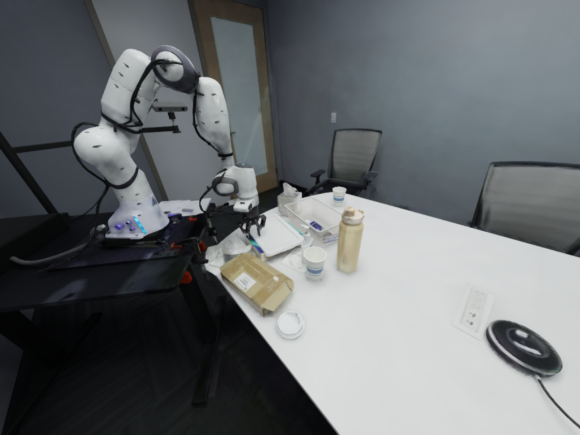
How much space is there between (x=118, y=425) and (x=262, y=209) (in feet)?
7.480

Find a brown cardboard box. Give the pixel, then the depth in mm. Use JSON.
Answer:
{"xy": [251, 278], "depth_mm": 742}

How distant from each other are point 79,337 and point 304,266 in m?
1.611

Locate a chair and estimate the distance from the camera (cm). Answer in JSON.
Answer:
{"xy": [352, 165], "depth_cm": 213.7}

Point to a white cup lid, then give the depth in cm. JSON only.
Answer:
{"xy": [291, 320], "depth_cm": 63.2}

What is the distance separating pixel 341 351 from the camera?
566 millimetres

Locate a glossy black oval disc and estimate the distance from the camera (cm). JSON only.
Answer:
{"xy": [541, 358], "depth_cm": 49.6}

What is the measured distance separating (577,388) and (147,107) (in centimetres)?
137.9

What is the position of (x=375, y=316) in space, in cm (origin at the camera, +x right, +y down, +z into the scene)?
(27.9, 32.3, 65.0)

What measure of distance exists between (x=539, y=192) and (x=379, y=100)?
1.455 meters

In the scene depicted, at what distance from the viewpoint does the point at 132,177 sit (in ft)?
2.292

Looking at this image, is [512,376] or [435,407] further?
[512,376]

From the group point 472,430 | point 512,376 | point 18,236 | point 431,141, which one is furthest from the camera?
point 431,141

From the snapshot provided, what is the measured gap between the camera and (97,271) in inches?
27.90

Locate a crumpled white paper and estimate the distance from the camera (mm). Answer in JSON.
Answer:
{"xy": [231, 246], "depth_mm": 991}

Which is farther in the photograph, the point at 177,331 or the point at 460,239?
the point at 177,331

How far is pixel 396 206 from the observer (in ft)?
7.535

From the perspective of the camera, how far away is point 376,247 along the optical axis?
3.108ft

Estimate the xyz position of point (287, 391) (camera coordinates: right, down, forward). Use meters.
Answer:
(-0.014, 0.929, 1.071)

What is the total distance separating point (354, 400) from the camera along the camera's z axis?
472 millimetres

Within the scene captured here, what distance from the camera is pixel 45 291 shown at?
63.9 cm

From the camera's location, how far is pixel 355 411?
456 millimetres

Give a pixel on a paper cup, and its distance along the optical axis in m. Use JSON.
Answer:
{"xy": [315, 272], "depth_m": 0.757}
